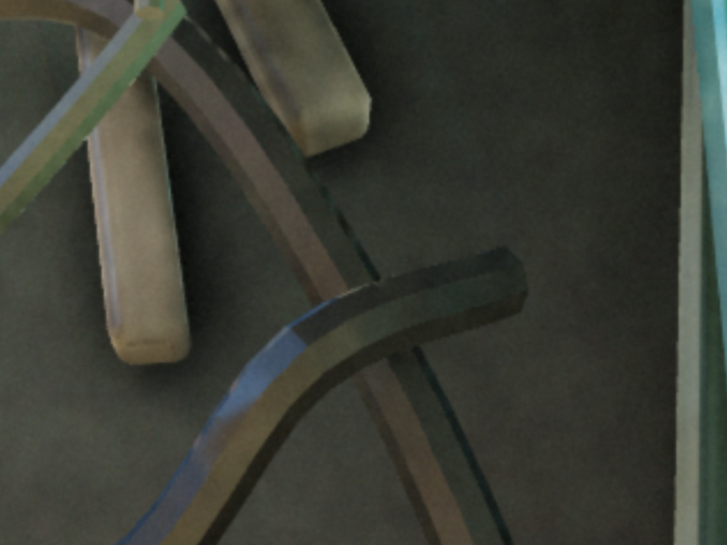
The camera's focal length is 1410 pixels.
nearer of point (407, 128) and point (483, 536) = Point (483, 536)
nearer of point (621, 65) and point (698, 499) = Point (698, 499)
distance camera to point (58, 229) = 176mm
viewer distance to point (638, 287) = 176mm
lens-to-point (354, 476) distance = 166mm
